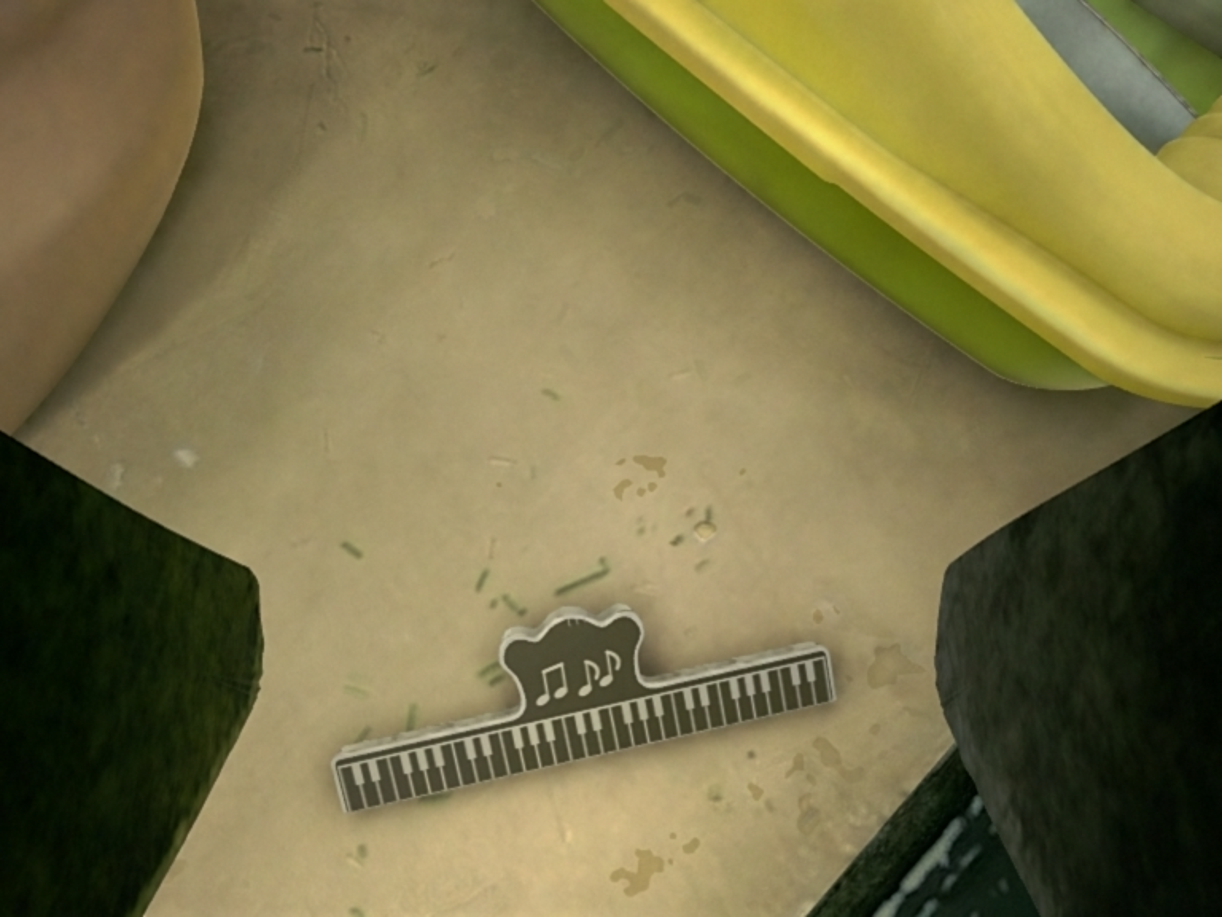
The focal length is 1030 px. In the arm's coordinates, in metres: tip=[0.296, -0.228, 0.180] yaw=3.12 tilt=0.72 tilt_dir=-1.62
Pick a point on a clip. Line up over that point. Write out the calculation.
Clip: pixel (586, 718)
Where the gripper would land: (588, 680)
Error right in the picture ≈ -0.001 m
Error up in the picture ≈ -0.011 m
Picture right, in the arm's axes = (cos(yaw), sin(yaw)) = (cos(3.12), sin(3.12)) = (-1.000, 0.022)
Picture up, in the arm's axes = (-sin(yaw), cos(yaw)) = (-0.022, -1.000)
Move = error right × picture right + error up × picture up = -0.001 × (-1.000, 0.022) + (-0.011) × (-0.022, -1.000) = (0.001, 0.011) m
Goal = tip + move = (0.296, -0.228) + (0.001, 0.011) = (0.297, -0.217) m
Length of the move = √(0.001² + 0.011²) = 0.011 m
Lined up already (within 0.02 m)? 0.011 < 0.02, so yes
